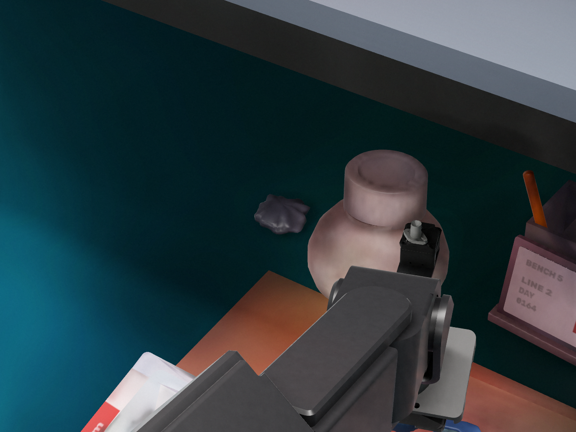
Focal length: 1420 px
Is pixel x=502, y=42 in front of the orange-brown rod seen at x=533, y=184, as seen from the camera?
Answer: yes
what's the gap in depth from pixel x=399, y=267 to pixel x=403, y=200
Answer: 0.19 m
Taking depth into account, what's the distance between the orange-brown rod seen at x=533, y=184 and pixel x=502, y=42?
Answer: 0.39 m
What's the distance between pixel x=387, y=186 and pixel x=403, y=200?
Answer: 0.02 m
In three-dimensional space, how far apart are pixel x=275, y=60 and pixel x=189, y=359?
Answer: 0.48 m
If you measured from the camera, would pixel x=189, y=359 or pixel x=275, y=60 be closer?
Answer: pixel x=189, y=359
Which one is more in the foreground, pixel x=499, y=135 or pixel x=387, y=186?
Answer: pixel x=387, y=186
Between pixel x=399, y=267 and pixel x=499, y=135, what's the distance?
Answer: 0.46 m
